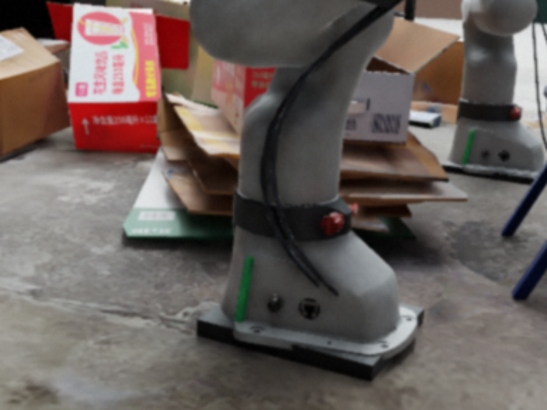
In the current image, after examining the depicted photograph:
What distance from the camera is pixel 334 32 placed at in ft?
2.633

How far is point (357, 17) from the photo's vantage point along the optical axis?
821 mm

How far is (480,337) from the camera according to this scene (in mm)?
907

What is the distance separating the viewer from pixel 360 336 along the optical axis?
2.714 ft

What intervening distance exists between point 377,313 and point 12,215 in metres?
0.638

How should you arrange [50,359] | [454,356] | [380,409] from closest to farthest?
[380,409], [50,359], [454,356]

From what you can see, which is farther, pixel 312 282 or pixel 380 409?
pixel 312 282

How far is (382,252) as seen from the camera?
1.188 m

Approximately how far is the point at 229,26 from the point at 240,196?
0.657ft

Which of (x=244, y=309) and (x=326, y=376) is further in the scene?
(x=244, y=309)

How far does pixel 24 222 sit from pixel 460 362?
26.51 inches

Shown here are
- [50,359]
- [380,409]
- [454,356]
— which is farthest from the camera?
[454,356]

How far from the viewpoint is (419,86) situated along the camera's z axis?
2.405 metres

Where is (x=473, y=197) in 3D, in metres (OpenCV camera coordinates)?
(0.376, -0.013, 1.505)

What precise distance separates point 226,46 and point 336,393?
0.344m

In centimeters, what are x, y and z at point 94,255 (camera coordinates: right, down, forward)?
(-24.0, 6.7, 109.0)

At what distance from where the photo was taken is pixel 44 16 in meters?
2.352

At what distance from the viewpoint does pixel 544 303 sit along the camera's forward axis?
3.336 feet

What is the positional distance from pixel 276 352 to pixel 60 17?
1211 mm

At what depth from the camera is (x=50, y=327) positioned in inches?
34.29

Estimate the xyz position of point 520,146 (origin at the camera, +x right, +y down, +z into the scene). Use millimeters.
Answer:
(507, -120, 1640)

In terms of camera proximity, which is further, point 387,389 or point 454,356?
point 454,356

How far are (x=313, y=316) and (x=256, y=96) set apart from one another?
424 millimetres
